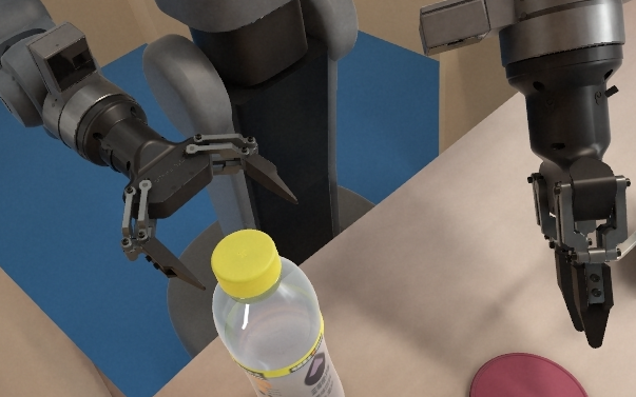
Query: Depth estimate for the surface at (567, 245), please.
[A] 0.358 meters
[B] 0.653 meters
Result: [A]
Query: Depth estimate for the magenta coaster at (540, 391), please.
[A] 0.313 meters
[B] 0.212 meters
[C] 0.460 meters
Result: [C]
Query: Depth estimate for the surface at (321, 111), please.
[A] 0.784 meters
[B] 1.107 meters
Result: [A]
